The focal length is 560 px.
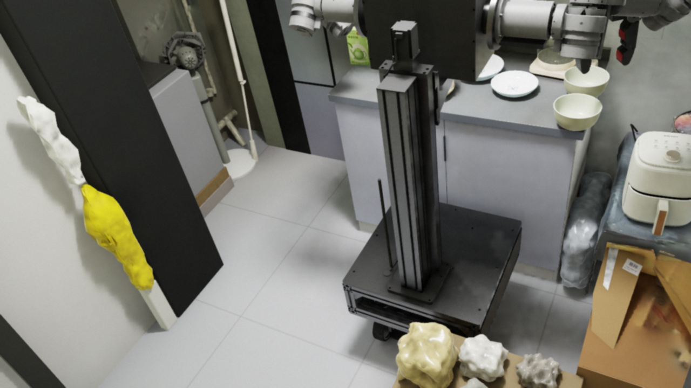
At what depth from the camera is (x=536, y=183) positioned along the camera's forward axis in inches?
82.57

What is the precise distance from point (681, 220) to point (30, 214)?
2130mm

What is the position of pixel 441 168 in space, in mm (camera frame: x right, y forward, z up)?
(387, 2273, 101)

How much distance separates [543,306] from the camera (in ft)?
7.614

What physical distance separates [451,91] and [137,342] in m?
1.720

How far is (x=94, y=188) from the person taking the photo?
6.578 feet

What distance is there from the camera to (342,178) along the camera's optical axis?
3146mm

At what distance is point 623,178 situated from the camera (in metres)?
2.022

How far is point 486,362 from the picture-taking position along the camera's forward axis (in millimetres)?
1655

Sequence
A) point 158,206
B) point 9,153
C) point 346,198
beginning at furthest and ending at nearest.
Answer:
point 346,198 > point 158,206 > point 9,153

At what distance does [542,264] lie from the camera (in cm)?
235.2

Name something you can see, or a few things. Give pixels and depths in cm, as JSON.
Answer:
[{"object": "pale green bowl", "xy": [574, 105], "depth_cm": 192.4}, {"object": "small white plate", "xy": [514, 80], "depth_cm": 214.5}]

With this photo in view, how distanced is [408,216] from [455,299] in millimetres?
395

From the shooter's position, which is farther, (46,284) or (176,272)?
(176,272)

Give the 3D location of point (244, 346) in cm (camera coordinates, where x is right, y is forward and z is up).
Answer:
(-42.9, 238.8, -64.9)

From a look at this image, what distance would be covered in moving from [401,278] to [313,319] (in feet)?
2.149

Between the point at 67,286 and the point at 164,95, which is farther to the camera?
the point at 164,95

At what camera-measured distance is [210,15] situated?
3.173 m
